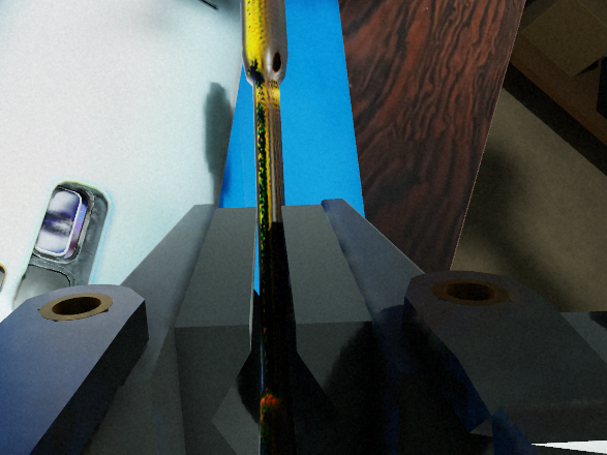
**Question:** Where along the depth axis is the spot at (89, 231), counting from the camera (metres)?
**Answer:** 0.130

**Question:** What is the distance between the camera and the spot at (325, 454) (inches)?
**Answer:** 2.4

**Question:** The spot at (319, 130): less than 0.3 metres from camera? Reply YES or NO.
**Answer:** YES

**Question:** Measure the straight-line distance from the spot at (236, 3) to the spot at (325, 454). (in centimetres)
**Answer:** 16.3

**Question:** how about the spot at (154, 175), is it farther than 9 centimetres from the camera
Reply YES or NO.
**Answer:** YES

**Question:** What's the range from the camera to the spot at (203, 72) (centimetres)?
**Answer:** 16.7

